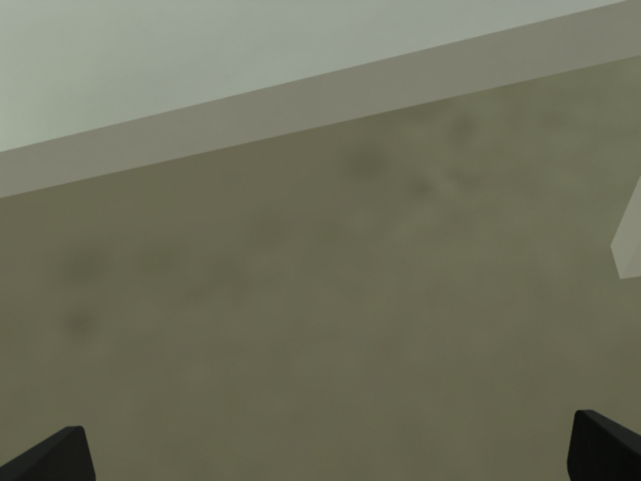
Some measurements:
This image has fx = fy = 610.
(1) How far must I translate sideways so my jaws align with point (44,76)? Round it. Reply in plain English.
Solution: Relative to the jaws, the side-to-side position of point (44,76) is 5 in left.
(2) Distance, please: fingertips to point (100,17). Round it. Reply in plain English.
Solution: The distance separating point (100,17) from the fingertips is 9 in.
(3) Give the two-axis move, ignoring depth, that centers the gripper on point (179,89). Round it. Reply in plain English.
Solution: The end effector points straight at point (179,89) after shifting 2 in left and 1 in up.
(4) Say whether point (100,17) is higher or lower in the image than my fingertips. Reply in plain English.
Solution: In the image, point (100,17) appears higher than the fingertips.
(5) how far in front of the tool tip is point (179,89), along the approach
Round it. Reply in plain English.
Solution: Looking down the gripper's axis, the fingertips are behind point (179,89) by 6 in.
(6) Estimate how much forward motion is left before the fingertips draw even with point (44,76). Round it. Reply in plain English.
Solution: The forward offset of point (44,76) from the gripper's fingertips along the gripper's pointing direction is 7 in.
